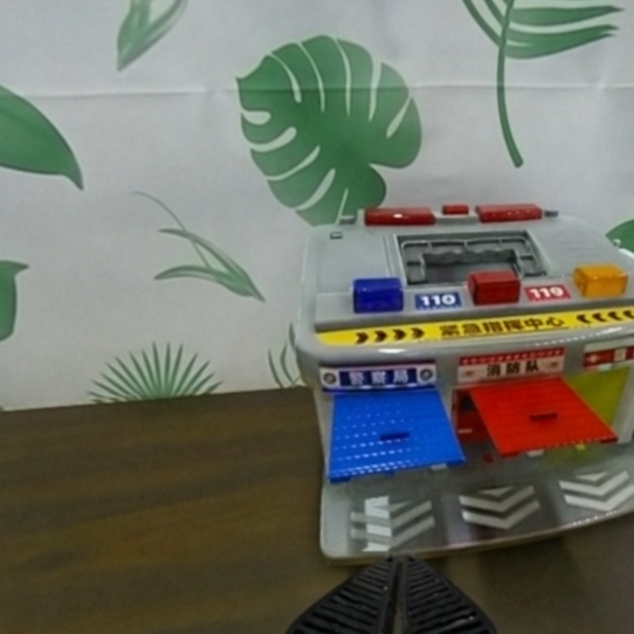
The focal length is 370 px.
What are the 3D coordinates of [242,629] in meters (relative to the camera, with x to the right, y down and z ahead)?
(-0.028, 0.163, 0.215)

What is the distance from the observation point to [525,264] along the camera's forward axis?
0.239 m

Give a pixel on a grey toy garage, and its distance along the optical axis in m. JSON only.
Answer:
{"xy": [383, 380], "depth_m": 0.190}

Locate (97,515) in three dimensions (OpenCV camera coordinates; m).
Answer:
(-0.127, 0.133, 0.307)

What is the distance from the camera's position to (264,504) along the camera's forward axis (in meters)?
0.280

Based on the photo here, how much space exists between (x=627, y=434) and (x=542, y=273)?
13.7 cm

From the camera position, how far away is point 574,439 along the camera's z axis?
0.444 feet

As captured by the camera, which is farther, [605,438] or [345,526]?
[345,526]

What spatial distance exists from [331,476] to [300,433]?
0.187m

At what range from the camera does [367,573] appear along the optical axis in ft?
0.430

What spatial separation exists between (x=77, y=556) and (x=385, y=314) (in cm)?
23.8

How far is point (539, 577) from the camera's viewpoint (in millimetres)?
185

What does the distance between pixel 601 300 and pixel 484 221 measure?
0.115 m

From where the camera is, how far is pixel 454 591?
0.368 feet

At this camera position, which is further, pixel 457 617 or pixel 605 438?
pixel 605 438

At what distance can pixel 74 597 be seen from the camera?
10.20 inches

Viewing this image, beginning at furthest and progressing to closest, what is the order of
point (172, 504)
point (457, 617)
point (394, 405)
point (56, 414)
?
1. point (56, 414)
2. point (172, 504)
3. point (394, 405)
4. point (457, 617)

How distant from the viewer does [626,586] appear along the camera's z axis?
166 millimetres
